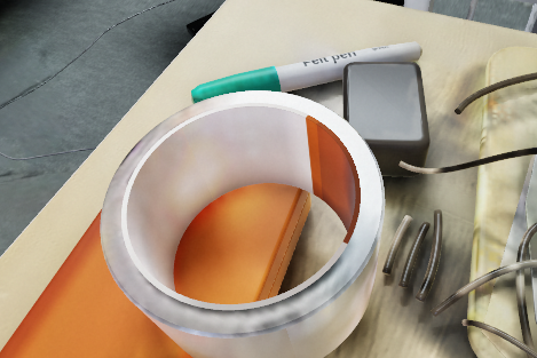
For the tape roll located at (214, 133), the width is 0.101 m.
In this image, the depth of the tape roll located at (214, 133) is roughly 0.180 m.
